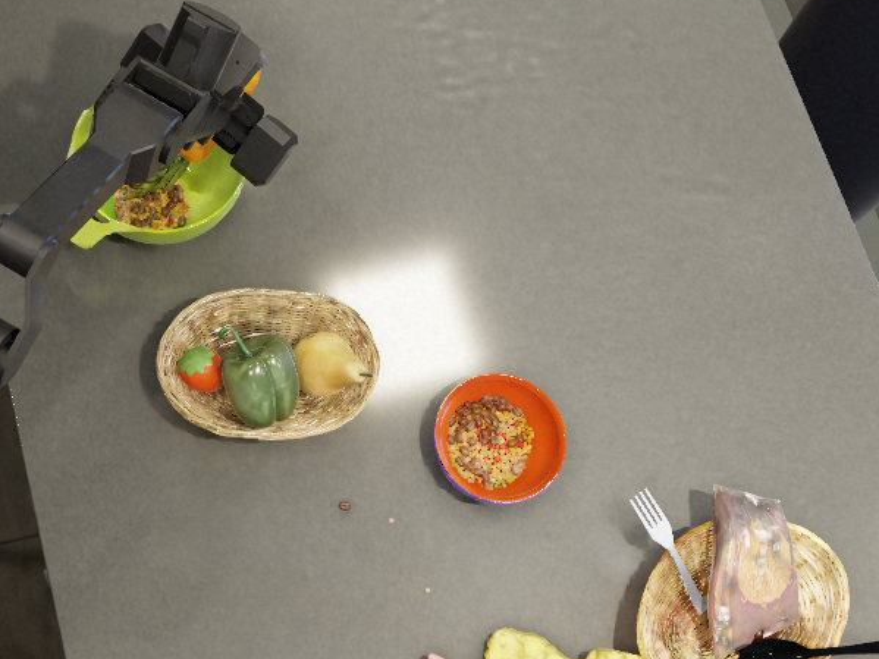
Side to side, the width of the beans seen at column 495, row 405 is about 0.08 metres.
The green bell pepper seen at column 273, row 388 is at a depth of 1.43 metres.
